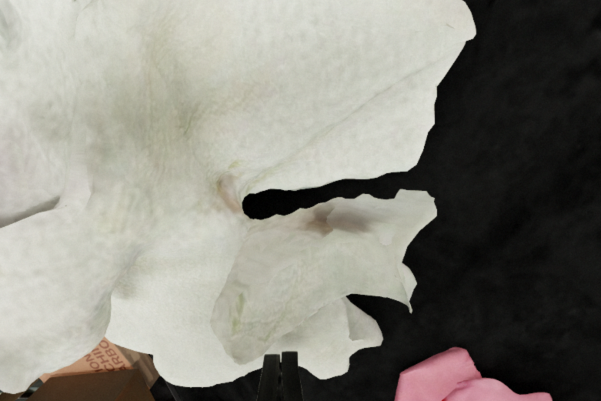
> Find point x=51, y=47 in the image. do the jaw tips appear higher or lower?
In the image, the jaw tips appear lower than point x=51, y=47.
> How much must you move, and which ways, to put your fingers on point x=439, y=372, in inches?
3.4 inches to the right, 1.2 inches down and 1.7 inches forward, relative to the hand.
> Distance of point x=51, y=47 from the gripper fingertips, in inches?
Something like 6.1 inches.
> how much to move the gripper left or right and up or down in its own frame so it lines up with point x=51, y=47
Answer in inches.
The alignment correction needed for point x=51, y=47 in the end effector's frame is 3.2 inches to the left and 5.1 inches up.
